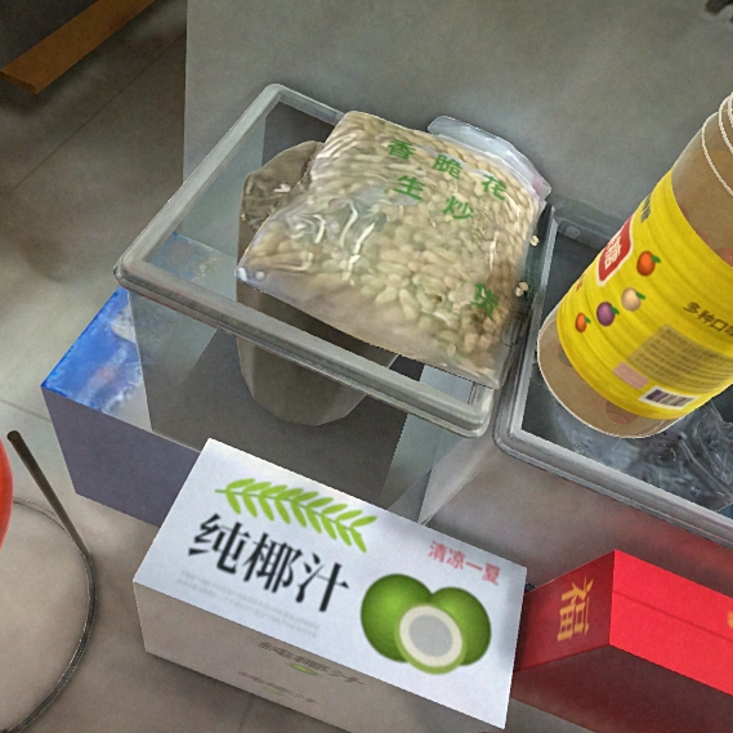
hey which is further back, the coconut juice box at pixel (303, 606) or the surface at (25, 258)
=> the surface at (25, 258)
hey which is further back, the surface at (99, 259) or the surface at (23, 643)
=> the surface at (99, 259)
hey which is further back, the surface at (709, 628) or the surface at (528, 165)
=> the surface at (528, 165)
hey which is further back, the surface at (412, 503) or the surface at (624, 561)
=> the surface at (412, 503)
If you measured straight from the coconut juice box at pixel (303, 606) to the surface at (25, 258) with a ruler, what would you get (cm)?
=> ~91.1 cm
Could you work out the distance between the surface at (99, 259) and the surface at (412, 503) (cm)?
=> ~81.3 cm
Can you estimate how far the surface at (23, 643) is from the surface at (624, 561) (cm)?
=> ~76.3 cm
